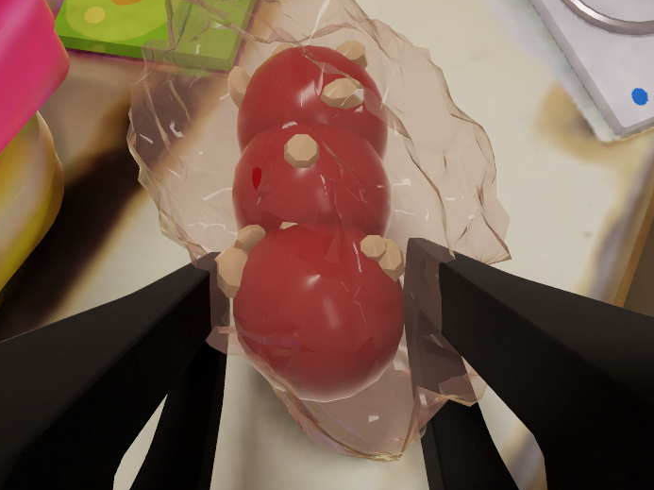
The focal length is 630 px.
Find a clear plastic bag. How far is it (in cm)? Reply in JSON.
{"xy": [331, 228], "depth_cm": 8.5}
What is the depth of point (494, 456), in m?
0.088
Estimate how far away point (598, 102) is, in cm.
16.0
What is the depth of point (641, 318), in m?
0.057
